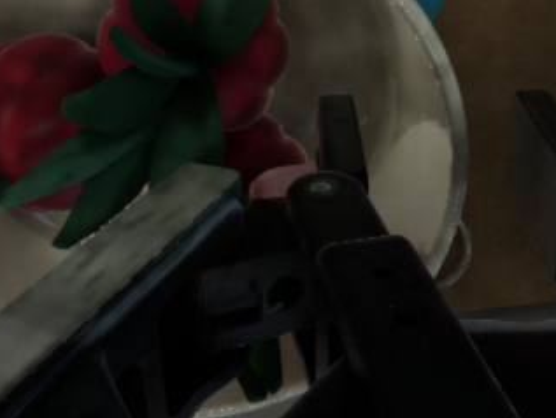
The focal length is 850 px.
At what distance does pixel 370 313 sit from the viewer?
91mm

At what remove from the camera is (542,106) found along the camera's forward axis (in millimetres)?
155

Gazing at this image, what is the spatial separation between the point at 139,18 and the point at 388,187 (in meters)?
0.09

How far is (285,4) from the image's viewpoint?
0.676ft

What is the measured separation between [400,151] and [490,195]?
0.160 ft

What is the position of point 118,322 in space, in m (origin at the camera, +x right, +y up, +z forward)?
(-0.018, -0.013, 0.099)

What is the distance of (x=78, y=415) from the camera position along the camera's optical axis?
3.39 inches

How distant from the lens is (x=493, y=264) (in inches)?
10.08

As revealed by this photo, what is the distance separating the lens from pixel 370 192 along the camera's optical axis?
22.1 cm

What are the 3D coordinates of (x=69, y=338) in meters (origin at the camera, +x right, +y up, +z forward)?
(-0.022, -0.014, 0.092)

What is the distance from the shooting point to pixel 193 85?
0.15 m

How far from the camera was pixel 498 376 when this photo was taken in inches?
3.62

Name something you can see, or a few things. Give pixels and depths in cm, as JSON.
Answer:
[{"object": "red radish", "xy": [171, 21], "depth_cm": 14.8}]
